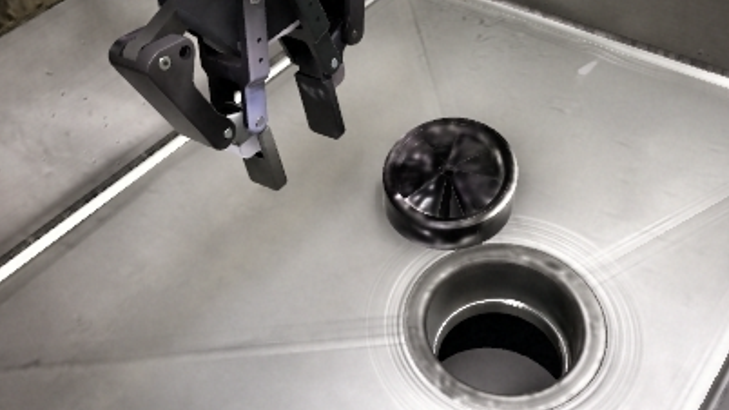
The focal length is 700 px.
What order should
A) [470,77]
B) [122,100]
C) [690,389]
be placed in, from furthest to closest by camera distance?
1. [470,77]
2. [122,100]
3. [690,389]

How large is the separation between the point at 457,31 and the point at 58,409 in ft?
1.334

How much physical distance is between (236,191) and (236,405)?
158 millimetres

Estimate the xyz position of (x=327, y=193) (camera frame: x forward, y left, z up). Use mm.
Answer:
(474, 25, 8)

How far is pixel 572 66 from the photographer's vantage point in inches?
21.10

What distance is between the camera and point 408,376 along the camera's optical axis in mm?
382

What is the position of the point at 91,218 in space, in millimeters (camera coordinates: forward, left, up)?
(471, 185, -9)

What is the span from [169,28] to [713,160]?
0.361 metres

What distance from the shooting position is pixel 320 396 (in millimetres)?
377

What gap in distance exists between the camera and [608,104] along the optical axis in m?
0.505

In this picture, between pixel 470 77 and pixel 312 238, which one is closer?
pixel 312 238

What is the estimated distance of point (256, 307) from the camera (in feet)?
1.370

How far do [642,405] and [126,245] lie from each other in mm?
321

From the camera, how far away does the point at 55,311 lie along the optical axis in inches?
16.67

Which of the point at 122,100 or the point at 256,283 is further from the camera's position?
the point at 122,100

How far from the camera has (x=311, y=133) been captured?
51.3cm

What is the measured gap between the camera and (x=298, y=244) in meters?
0.447
